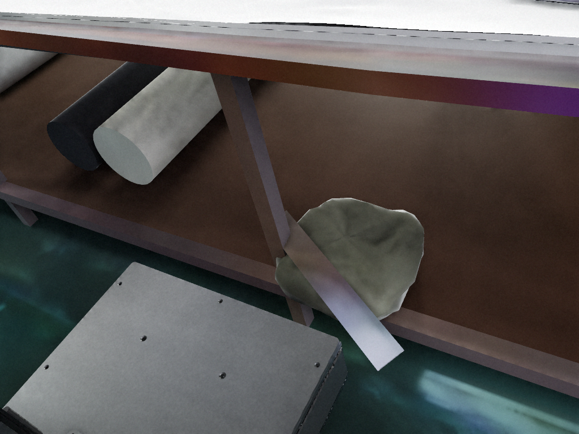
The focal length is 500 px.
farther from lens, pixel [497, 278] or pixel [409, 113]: Pixel [409, 113]
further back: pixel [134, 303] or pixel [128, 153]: Pixel [128, 153]
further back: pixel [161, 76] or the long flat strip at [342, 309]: Pixel [161, 76]
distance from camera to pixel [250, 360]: 87.2 centimetres
